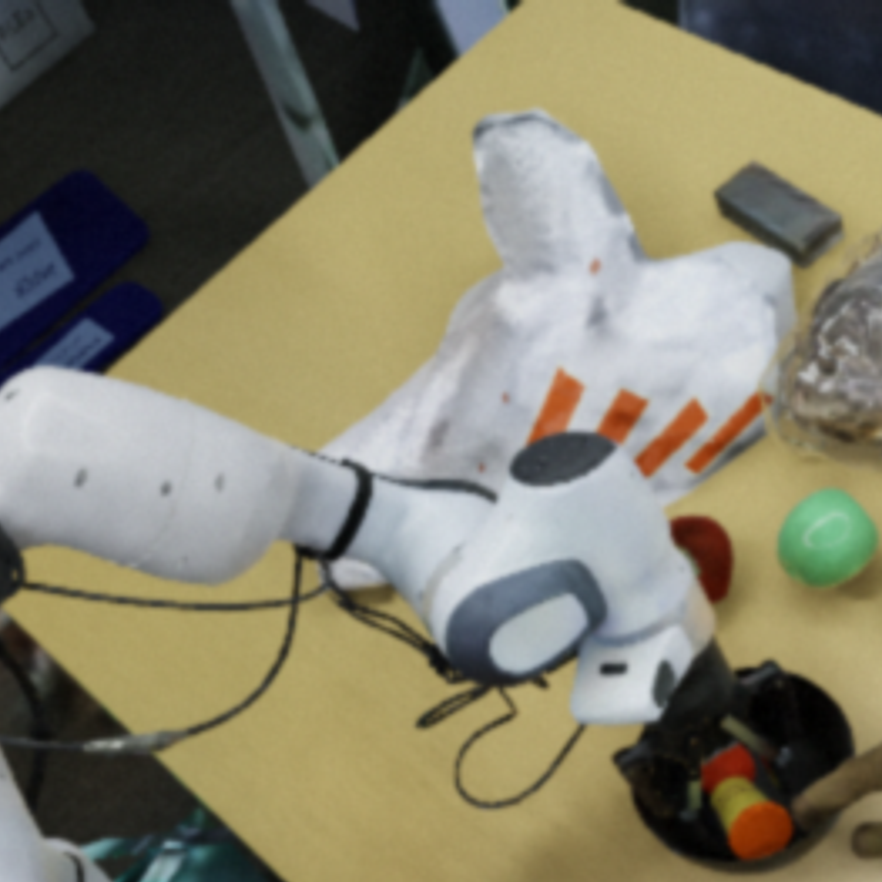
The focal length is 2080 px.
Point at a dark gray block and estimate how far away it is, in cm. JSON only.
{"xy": [816, 223], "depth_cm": 187.7}
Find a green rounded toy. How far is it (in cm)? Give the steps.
Position in the image: (840, 544)
Edge pixels: (790, 576), (859, 506)
Size in the image = sqrt((859 - 790)^2 + (576 - 506)^2) = 98 px
True size: about 8.0 cm
Distance from the camera = focal length * true size / size in the image = 2080 * 8.0 / 98 = 169.8 cm
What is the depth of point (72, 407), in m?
1.221
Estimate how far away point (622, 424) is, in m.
1.773
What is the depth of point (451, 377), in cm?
186.1
